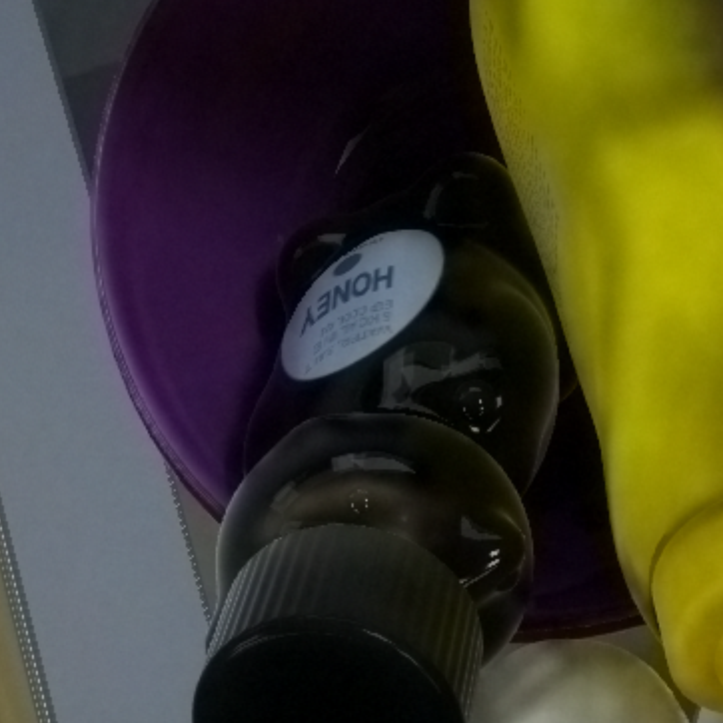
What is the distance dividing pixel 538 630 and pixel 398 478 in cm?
5.5

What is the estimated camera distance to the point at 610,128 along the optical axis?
285 mm

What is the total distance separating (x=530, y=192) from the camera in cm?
33.8

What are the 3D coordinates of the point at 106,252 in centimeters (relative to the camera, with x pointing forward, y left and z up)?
(34.0, 4.7, 2.0)

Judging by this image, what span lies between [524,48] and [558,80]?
0.016m

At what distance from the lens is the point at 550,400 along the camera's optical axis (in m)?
0.318

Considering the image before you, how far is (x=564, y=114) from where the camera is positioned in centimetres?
29.8

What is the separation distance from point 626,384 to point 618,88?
0.053 m

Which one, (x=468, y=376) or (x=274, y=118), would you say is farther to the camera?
(x=274, y=118)

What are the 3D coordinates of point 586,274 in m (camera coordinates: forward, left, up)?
(0.281, -0.034, 0.013)

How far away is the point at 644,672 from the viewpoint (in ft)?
0.884

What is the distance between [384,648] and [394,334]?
84 mm

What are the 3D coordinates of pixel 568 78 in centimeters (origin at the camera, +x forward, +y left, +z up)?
(30.2, -3.3, 4.6)

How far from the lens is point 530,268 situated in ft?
1.157

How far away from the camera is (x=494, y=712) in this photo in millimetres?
262

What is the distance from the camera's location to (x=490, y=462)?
291 mm

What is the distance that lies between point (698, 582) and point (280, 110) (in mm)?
168

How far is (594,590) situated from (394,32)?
129 millimetres

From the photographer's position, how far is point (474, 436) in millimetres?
306
